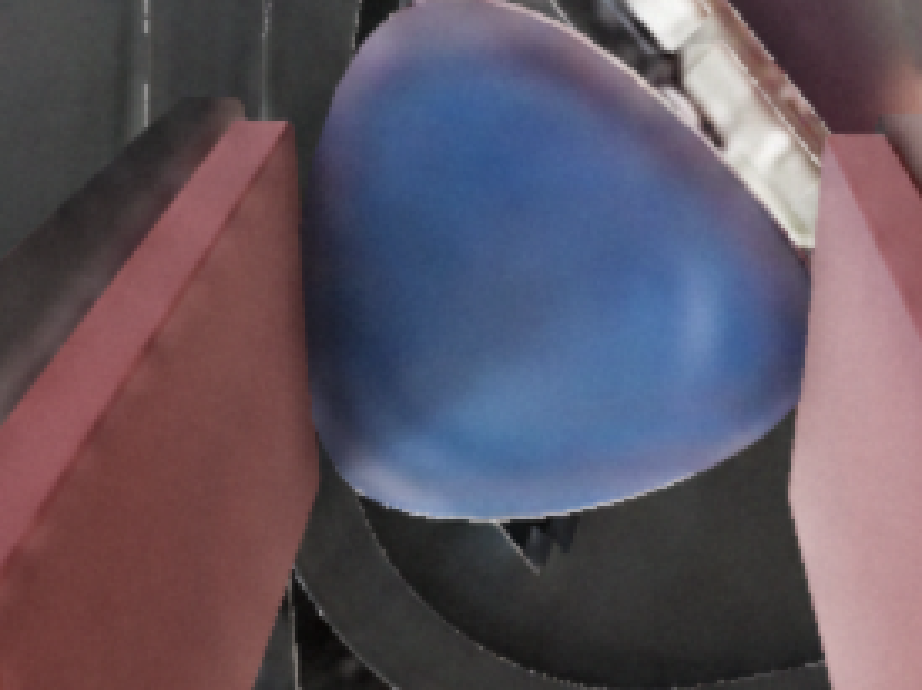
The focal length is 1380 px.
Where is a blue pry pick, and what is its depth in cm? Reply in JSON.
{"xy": [444, 303], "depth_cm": 7.7}
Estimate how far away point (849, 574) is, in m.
0.064
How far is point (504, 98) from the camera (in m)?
0.072
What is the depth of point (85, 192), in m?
0.061
